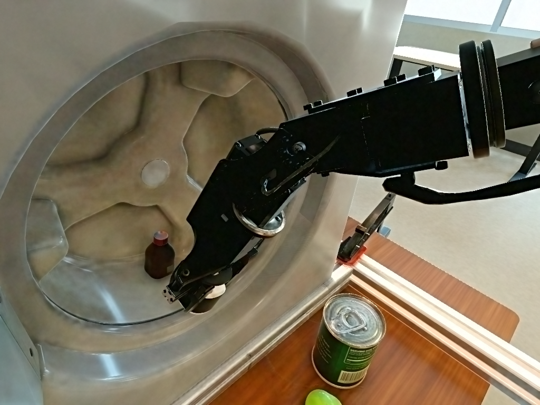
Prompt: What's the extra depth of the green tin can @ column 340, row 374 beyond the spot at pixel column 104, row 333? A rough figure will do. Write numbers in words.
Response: Eleven centimetres

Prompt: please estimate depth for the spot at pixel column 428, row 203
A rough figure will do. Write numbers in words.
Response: Fifteen centimetres

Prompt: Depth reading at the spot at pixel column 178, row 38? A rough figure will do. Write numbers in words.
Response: Eighteen centimetres

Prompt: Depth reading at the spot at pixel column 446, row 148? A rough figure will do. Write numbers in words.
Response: Twelve centimetres

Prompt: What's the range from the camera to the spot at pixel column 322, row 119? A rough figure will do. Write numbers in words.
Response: Fifteen centimetres

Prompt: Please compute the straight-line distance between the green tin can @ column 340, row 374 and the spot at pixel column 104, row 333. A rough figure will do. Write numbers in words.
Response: Twenty-five centimetres

